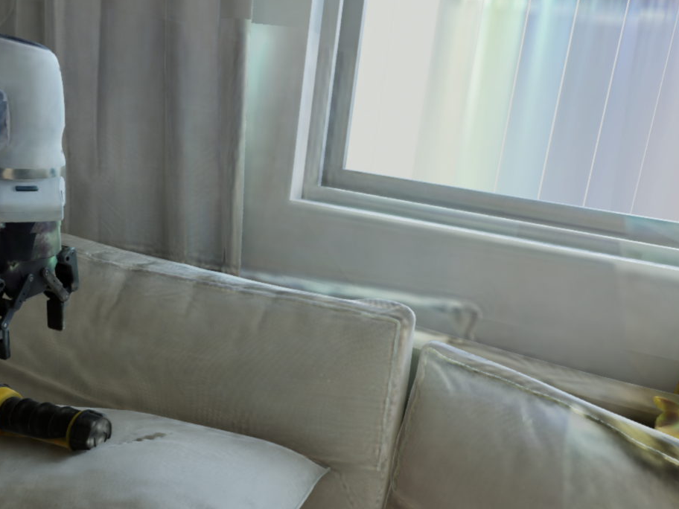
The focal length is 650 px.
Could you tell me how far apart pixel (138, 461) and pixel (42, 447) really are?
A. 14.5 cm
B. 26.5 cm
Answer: A
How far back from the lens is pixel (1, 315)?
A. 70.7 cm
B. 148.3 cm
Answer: A
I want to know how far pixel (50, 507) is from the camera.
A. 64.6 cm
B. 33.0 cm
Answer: A
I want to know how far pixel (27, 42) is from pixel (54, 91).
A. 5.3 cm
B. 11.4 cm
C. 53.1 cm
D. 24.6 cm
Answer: A
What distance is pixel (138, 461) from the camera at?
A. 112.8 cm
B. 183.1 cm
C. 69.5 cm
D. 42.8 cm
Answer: C
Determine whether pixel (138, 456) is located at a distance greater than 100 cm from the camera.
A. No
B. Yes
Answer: A
